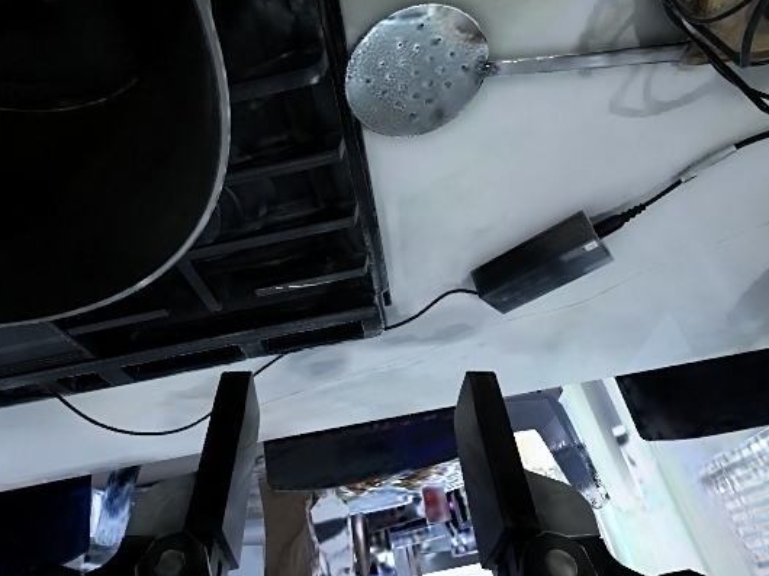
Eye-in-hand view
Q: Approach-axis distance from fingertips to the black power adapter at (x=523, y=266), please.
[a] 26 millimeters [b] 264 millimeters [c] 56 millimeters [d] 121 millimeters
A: b
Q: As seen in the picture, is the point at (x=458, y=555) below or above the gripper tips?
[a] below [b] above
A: a
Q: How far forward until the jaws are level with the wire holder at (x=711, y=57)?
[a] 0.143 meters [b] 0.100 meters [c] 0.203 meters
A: c
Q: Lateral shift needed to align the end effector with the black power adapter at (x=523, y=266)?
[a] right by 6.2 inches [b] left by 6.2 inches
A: a
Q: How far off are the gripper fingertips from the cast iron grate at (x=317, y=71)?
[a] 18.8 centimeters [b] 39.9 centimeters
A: a
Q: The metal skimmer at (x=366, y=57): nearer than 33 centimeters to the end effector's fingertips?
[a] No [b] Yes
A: b
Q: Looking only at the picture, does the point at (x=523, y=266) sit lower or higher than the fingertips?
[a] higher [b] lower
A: a
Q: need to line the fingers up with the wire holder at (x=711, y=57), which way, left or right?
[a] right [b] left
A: a
